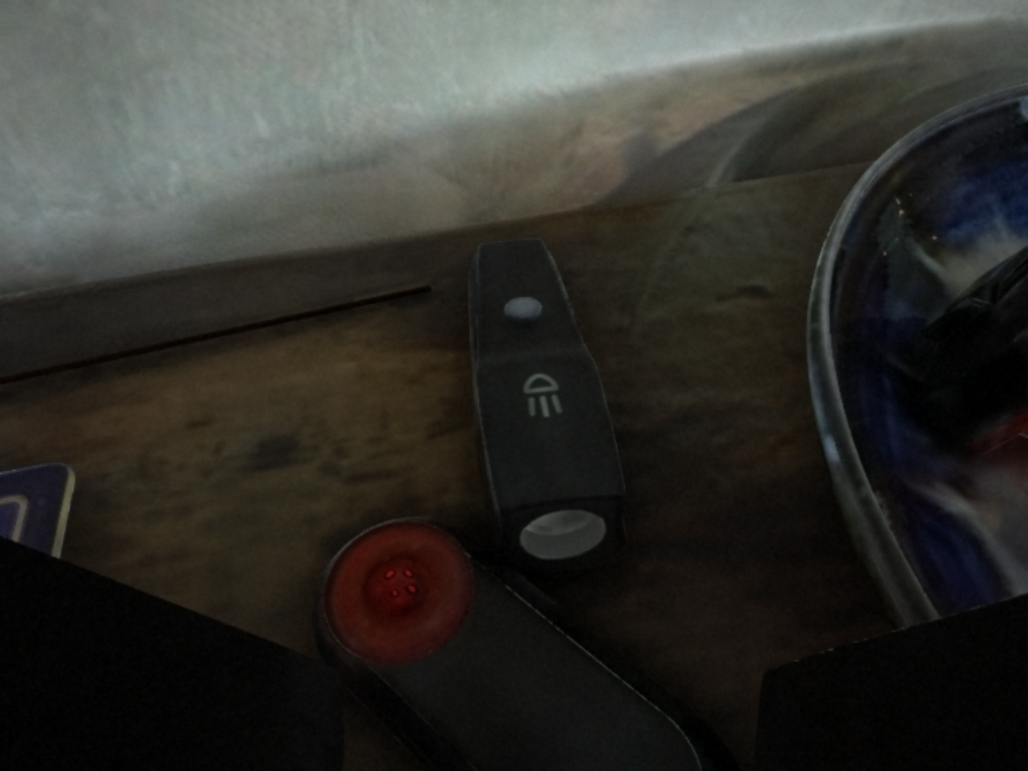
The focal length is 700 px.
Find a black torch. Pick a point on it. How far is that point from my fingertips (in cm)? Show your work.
Where the fingertips would meet: at (550, 710), depth ≈ 7.5 cm
Black torch: at (540, 387), depth ≈ 15.9 cm
Ahead = object depth − fingertip depth = 15.9 − 7.5 = 8.4 cm
Right of the fingertips ≈ 0.2 cm
Down from the fingertips ≈ -3.5 cm
Total distance = √(ahead² + right² + down²) = √(8.4² + 0.2² + (-3.5)²) = 9.1 cm
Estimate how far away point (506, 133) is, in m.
0.249
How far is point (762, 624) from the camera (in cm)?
16.1
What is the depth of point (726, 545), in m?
0.174
